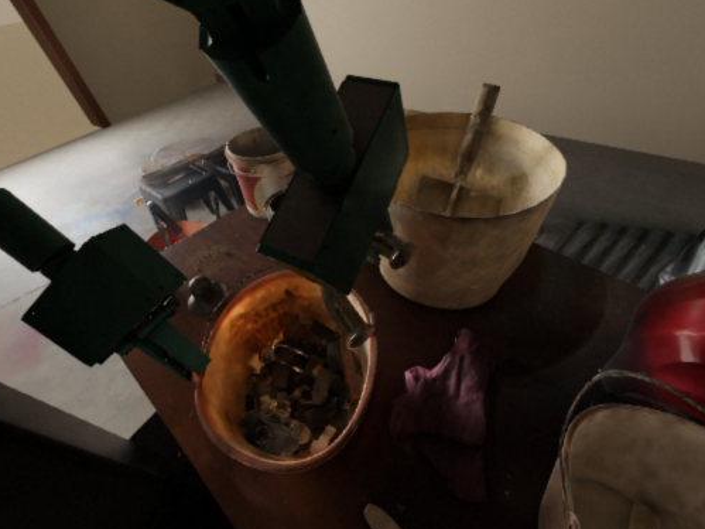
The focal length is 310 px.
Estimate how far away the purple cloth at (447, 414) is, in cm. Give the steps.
Physical span ≈ 14.8 cm
Edges: (387, 414), (484, 415)
Span in pixels = √((484 - 387)² + (415 - 414)²) = 97 px
Depth = focal length × physical span / span in pixels = 310 × 14.8 / 97 = 47.3 cm
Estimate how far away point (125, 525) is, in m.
0.49
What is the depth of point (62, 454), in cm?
36.3
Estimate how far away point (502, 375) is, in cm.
54.5
